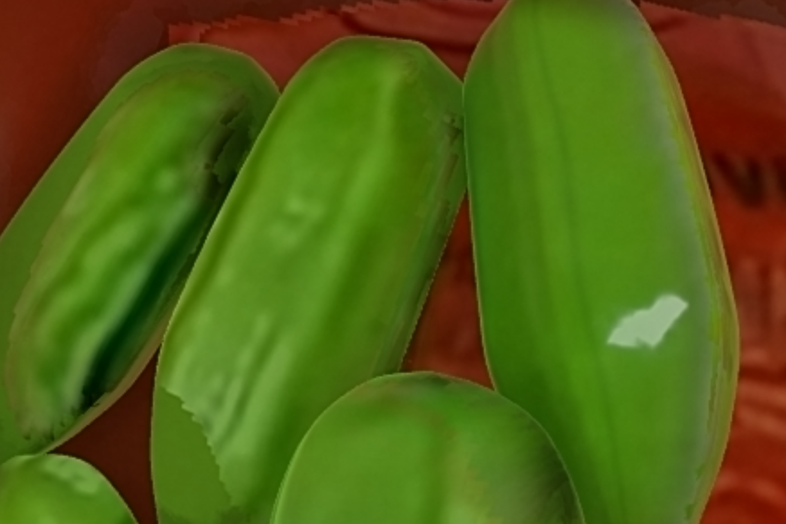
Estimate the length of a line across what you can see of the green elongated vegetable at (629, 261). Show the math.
True span ≈ 4.5 cm
Edge pixels: (476, 278), (724, 251)
Span in pixels = sqrt((724 - 476)^2 + (278 - 251)^2) = 249 px
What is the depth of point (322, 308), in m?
0.112
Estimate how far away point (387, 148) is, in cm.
12.4
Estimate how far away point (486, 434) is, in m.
0.082
